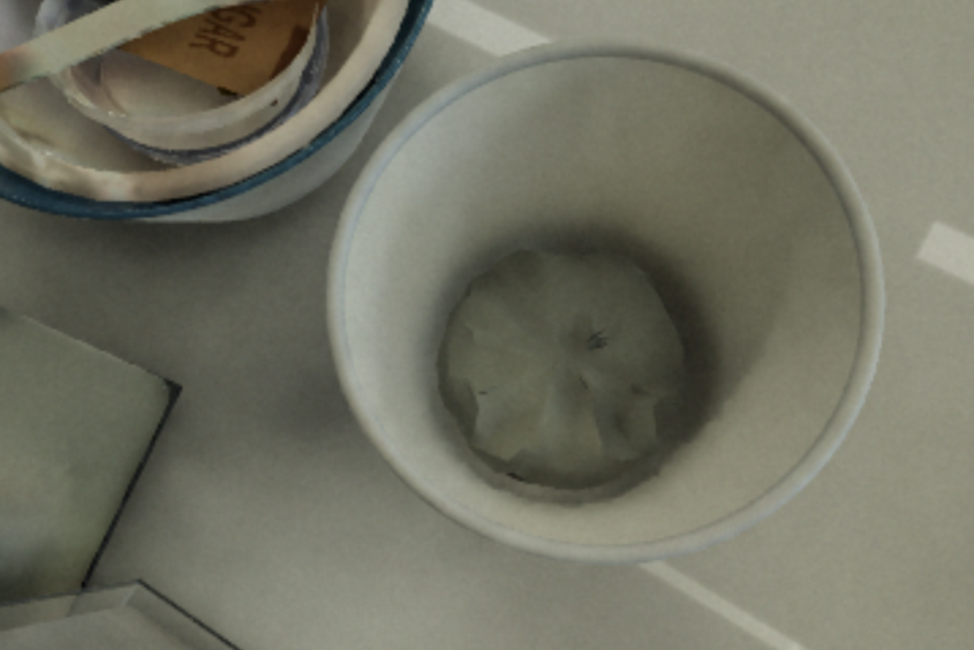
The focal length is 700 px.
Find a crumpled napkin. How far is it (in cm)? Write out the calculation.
Pixel: (605, 344)
Edge pixels: (435, 368), (691, 368)
Size in the image = 691 - 435 = 256 px
Real size ~ 6.0 cm
Depth = focal length * real size / size in the image = 700 * 6.0 / 256 = 16.4 cm
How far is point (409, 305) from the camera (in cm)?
15.6
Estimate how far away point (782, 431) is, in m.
0.121
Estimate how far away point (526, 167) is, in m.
0.149
